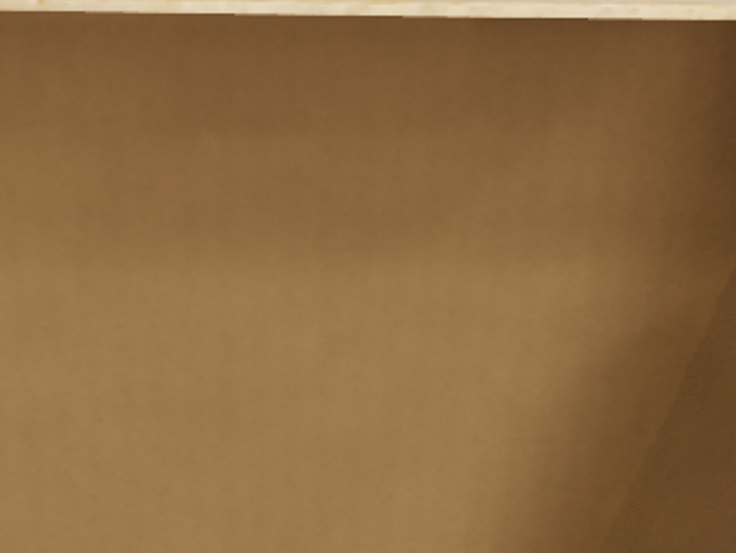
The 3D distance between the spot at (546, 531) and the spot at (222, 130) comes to 13.2 cm.
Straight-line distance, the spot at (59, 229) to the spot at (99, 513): 7.4 cm.
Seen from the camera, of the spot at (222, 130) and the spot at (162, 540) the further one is the spot at (162, 540).
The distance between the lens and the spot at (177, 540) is 36.0 cm.
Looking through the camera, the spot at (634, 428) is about 36.4 cm away.
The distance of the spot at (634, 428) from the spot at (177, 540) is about 11.0 cm.
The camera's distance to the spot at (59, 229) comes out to 31.7 cm.
